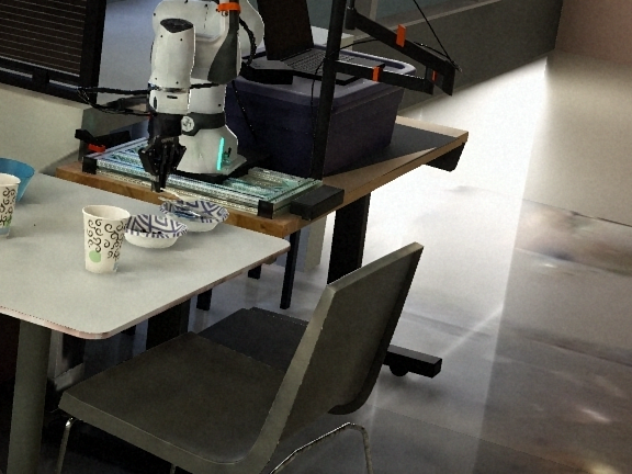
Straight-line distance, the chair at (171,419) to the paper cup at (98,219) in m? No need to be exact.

0.5 m

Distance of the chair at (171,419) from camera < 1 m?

No

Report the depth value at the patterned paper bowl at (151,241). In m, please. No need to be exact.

3.3 m

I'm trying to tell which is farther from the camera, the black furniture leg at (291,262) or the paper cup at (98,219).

The black furniture leg

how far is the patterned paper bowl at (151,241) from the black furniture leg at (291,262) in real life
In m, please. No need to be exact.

2.0 m

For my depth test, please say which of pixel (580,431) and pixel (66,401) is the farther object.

Pixel (580,431)

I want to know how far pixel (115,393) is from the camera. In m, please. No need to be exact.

3.3 m

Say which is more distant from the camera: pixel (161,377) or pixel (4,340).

Pixel (4,340)

